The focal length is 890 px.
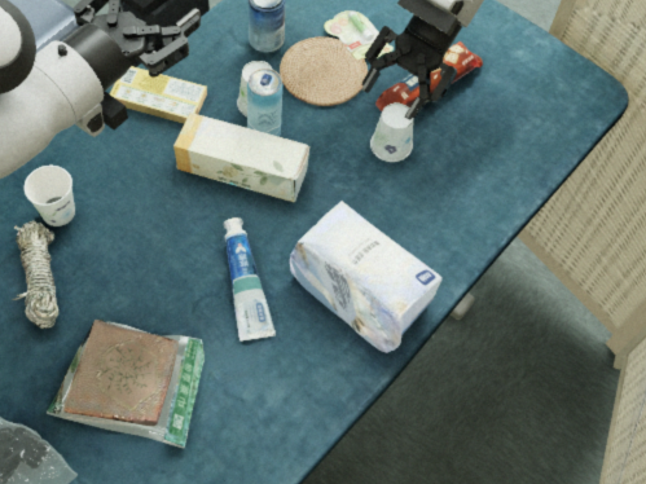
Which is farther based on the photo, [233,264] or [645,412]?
[645,412]

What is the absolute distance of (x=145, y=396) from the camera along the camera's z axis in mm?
1268

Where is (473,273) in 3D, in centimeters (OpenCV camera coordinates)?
(23.9, 5.1, 142.4)

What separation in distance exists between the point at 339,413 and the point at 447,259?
1.028ft

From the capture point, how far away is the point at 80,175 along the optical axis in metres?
1.47

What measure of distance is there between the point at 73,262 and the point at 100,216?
0.09 m

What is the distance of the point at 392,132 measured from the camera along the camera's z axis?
1.46 metres

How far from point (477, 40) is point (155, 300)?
774 mm

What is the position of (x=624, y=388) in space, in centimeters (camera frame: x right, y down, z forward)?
(68.7, 33.5, 204.4)

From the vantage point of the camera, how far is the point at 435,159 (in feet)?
5.01

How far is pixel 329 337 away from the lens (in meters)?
1.36

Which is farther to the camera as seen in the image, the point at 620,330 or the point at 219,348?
the point at 620,330

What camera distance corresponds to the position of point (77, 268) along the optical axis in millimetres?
1388

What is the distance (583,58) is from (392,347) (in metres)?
0.71

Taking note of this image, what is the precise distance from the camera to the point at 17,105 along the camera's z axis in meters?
0.97

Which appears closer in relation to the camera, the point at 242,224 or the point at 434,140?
the point at 242,224

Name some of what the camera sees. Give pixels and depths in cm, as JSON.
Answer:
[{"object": "tissue pack", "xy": [333, 268], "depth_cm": 130.0}, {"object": "reddish-brown block", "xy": [136, 392], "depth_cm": 127.0}, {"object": "white paper cup", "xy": [396, 149], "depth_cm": 149.4}]

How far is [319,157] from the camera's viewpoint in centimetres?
151.6
